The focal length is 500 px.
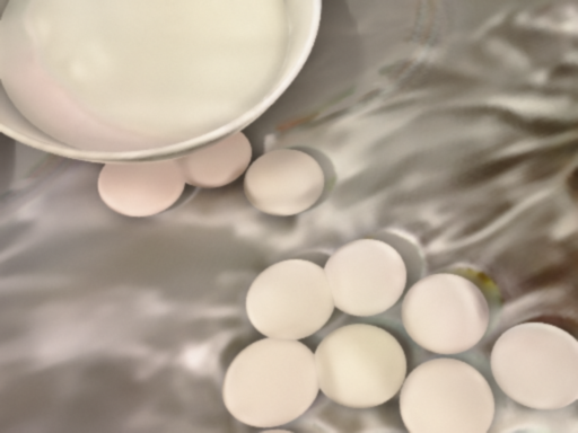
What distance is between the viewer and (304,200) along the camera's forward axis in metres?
0.249

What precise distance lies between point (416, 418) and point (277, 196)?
119mm

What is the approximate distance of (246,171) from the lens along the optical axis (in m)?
0.256

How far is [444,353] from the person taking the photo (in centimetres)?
22.6

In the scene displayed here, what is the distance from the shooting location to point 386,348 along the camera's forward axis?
22.3cm

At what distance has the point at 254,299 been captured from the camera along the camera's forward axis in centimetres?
22.9

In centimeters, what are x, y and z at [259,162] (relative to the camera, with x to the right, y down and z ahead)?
(-1.5, -2.7, 25.6)

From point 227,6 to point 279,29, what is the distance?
3.0cm

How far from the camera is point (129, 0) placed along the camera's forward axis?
0.260 meters

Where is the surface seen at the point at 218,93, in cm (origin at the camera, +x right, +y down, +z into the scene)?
(-3.5, -6.1, 24.6)

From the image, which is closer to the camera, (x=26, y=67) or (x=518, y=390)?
(x=518, y=390)

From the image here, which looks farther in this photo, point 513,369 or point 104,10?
point 104,10

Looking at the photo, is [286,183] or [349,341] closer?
[349,341]

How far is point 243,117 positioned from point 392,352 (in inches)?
4.82

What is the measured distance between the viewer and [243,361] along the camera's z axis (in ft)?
0.721

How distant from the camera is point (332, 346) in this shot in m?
0.222

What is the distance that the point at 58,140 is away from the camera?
23.5cm

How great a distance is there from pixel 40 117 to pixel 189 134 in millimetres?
72

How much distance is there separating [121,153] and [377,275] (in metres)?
0.126

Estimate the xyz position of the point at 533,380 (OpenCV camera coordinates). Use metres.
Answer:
(0.108, 0.072, 0.220)

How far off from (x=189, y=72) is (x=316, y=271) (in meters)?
0.116
